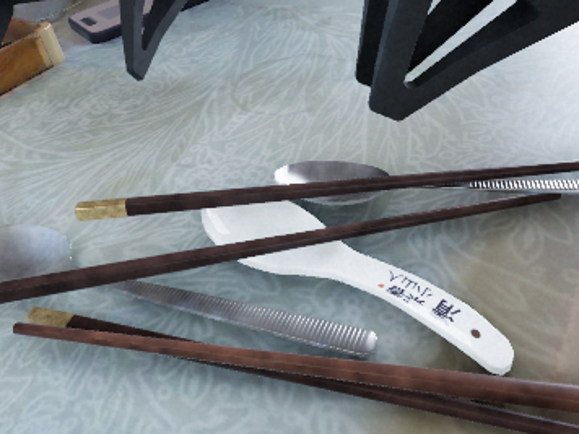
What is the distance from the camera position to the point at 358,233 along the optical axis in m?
0.238

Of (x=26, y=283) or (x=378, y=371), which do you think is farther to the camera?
(x=26, y=283)

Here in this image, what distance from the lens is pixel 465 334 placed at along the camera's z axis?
19.8cm

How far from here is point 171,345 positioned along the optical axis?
0.209 metres

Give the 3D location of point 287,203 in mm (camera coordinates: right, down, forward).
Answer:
(-1, -6, 264)

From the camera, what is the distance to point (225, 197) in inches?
9.98

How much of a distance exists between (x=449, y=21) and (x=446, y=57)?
2.7cm

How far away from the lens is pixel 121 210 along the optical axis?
0.253 m

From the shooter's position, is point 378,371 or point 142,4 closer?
point 378,371

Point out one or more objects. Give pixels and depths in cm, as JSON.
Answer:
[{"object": "white ceramic spoon", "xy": [321, 259], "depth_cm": 23.8}, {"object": "brown chopstick", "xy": [366, 182], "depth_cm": 25.5}]

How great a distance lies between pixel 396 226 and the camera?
0.788 ft

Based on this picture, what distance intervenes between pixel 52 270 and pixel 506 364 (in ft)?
0.627

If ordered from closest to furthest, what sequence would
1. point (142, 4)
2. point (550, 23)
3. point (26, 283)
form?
point (550, 23) < point (26, 283) < point (142, 4)

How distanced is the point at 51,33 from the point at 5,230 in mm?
230

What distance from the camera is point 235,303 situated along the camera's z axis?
0.234 m

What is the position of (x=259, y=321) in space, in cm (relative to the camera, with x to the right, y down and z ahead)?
(-1.1, 3.9, 22.5)

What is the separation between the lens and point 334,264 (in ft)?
0.760

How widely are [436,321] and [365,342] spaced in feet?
0.088
